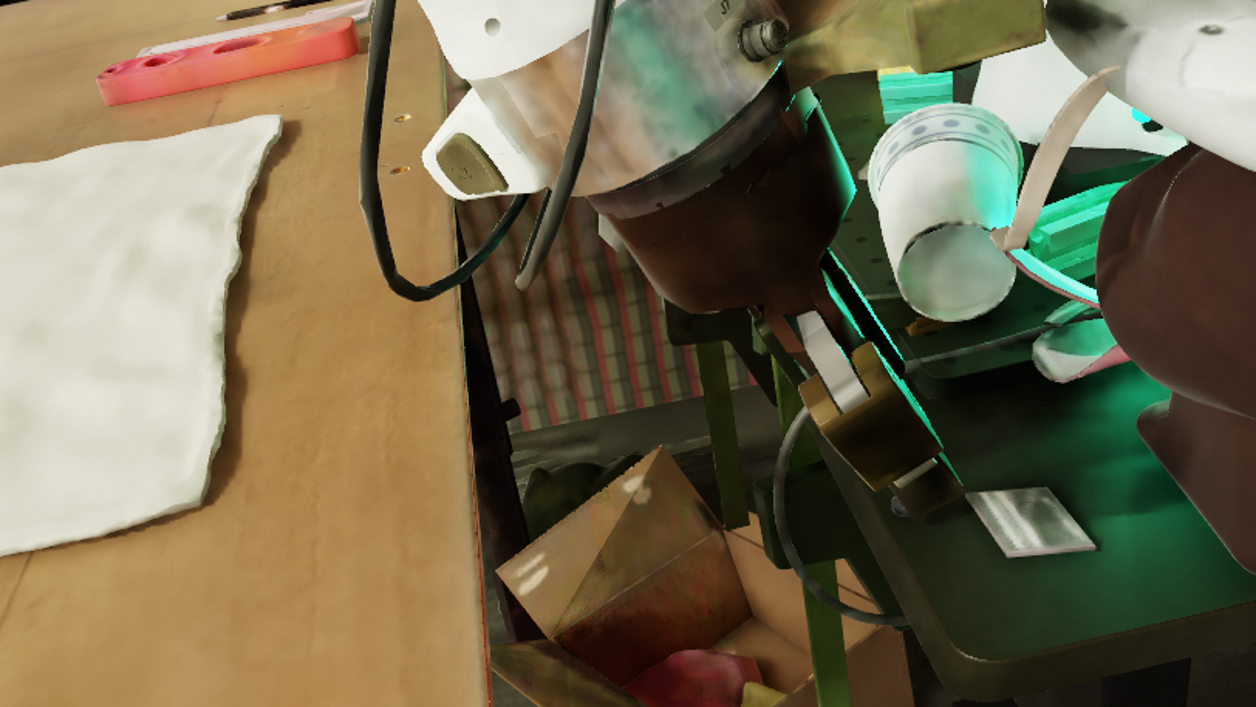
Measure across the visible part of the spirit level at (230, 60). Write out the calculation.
Physical size ≈ 17.1 cm
Endpoints: (99, 87), (358, 35)
Apparent size = √((358 - 99)² + (87 - 35)²) = 264 px
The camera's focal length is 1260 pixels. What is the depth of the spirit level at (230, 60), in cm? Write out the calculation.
Depth = focal length × physical size / apparent size = 1260 × 17.1 / 264 = 81.6 cm
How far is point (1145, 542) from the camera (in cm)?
44.5
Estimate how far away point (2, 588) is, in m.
0.392
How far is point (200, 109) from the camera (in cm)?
78.7
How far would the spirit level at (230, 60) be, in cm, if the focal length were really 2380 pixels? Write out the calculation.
Depth = focal length × physical size / apparent size = 2380 × 17.1 / 264 = 154.2 cm
